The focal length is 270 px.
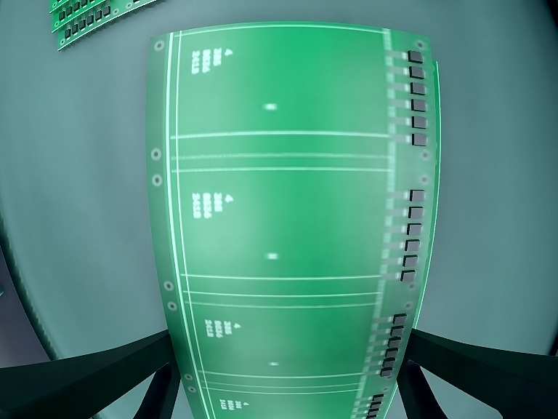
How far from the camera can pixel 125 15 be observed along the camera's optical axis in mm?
83

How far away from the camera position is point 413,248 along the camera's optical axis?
0.228ft

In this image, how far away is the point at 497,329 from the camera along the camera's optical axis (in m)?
0.117

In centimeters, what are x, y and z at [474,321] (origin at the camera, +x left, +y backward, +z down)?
(-10.9, -11.4, 6.2)

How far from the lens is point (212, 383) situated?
0.270ft

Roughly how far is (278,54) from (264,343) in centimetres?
8.3

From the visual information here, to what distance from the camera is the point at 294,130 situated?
0.066 meters

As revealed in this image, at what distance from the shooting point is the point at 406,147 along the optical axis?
6.6 centimetres

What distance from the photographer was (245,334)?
77 millimetres

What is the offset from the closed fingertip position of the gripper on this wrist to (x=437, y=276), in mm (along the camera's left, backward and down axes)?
(-69, -17, -19)

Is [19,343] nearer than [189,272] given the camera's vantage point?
No

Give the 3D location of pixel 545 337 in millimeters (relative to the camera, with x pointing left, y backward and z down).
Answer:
(-212, -124, 102)

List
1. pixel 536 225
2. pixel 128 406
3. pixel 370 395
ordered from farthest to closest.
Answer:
pixel 128 406 → pixel 536 225 → pixel 370 395

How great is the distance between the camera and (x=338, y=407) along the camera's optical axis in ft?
0.275

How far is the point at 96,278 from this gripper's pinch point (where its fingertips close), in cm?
9.3

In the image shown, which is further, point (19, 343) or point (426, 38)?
point (19, 343)

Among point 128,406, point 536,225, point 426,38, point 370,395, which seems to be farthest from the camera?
point 128,406

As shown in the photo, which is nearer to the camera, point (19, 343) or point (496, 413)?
point (19, 343)

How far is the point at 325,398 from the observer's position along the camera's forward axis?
0.270 ft

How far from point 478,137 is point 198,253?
12.2 cm

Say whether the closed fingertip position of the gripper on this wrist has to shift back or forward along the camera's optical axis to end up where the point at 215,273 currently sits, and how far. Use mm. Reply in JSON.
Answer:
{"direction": "back", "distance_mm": 17}

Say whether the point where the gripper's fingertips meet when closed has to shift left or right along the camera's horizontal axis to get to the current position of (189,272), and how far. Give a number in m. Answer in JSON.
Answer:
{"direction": "left", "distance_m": 0.030}

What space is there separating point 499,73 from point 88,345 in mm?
260

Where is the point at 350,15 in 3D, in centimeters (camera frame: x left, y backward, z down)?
(-2.8, -8.6, -7.6)

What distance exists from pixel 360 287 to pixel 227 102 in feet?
0.203

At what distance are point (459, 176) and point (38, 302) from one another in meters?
0.232
